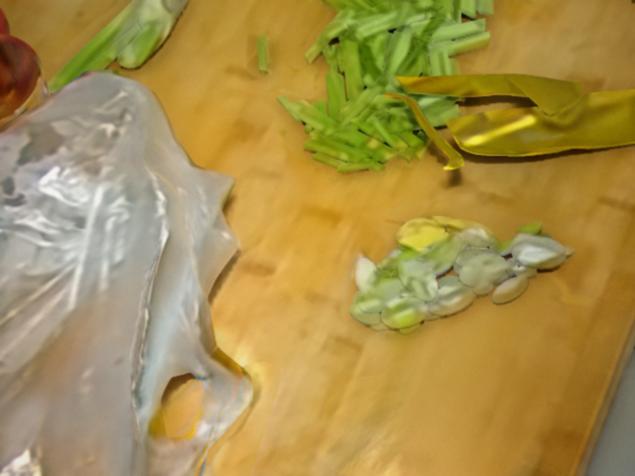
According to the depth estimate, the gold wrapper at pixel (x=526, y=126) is 1.20 metres from the camera.
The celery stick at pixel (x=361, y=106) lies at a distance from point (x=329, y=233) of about 0.08 metres.
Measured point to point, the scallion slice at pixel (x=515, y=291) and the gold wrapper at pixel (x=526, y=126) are 0.10 metres apart.
